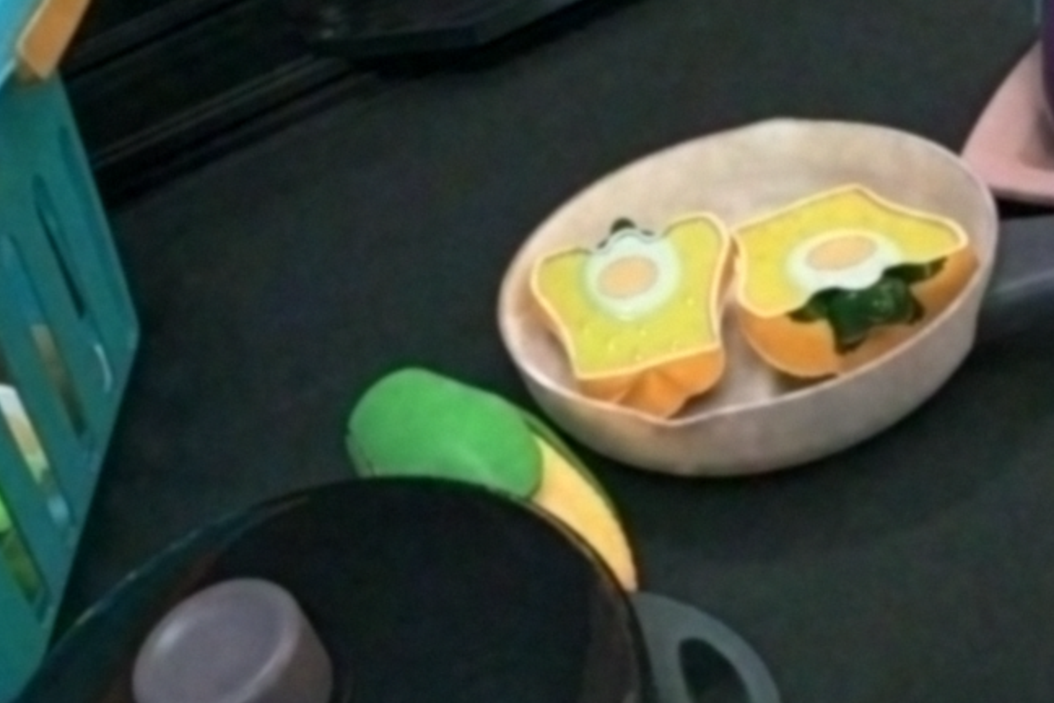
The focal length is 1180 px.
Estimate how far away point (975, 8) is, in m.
0.402
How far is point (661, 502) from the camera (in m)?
0.282
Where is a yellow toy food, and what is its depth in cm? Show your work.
Location: (653, 316)
Edge pixels: (569, 354), (735, 271)
Span in the image = √((735 - 569)² + (354 - 271)²) = 186 px
True span ≈ 4.8 cm
Distance from the camera = focal length × true span / span in the image = 1180 × 4.8 / 186 = 30.5 cm
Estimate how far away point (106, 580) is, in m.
0.331
